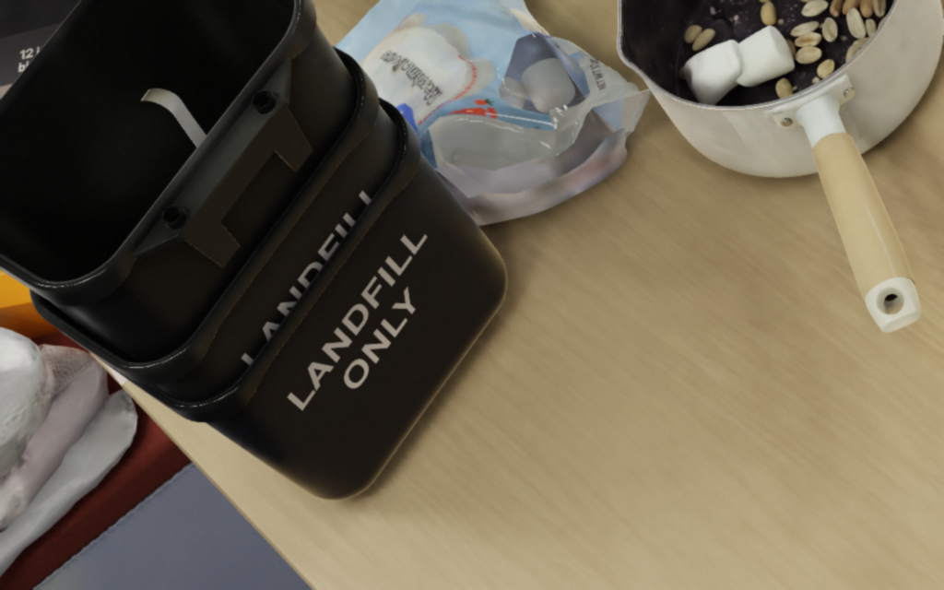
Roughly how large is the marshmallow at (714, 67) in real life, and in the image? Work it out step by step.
Physical size ~ 2.7 cm
Opposite edges: (706, 48), (726, 93)
Apparent size = sqrt((726 - 706)**2 + (93 - 48)**2) = 49 px
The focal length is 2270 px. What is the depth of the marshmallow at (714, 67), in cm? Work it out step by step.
Depth = focal length * physical size / apparent size = 2270 * 2.7 / 49 = 125.1 cm
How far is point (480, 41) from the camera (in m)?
1.29
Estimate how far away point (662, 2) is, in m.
1.28
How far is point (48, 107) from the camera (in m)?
1.11
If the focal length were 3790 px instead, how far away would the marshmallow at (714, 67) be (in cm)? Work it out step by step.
Depth = focal length * physical size / apparent size = 3790 * 2.7 / 49 = 208.8 cm
